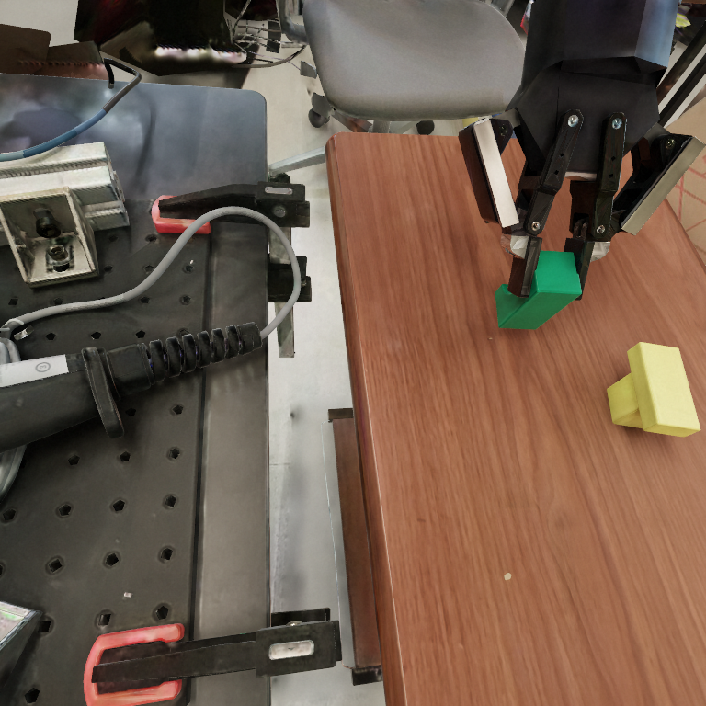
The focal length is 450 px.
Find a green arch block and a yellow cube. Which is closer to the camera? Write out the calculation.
Green arch block: pixel (552, 272), depth ≈ 28.1 cm
Yellow cube: pixel (628, 413), depth ≈ 31.4 cm
Depths: 28.1 < 31.4
Closer to the camera: green arch block
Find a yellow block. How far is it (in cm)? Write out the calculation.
Position in the image: (647, 360)
Endpoints: (650, 343), (673, 435)
Size in pixels = √((673 - 650)² + (435 - 343)²) = 95 px
True size ≈ 6.3 cm
Distance = focal length · true size / size in pixels = 450 · 6.3 / 95 = 29.8 cm
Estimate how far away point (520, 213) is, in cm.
27.0
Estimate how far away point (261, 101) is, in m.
0.414
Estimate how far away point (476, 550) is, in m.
0.277
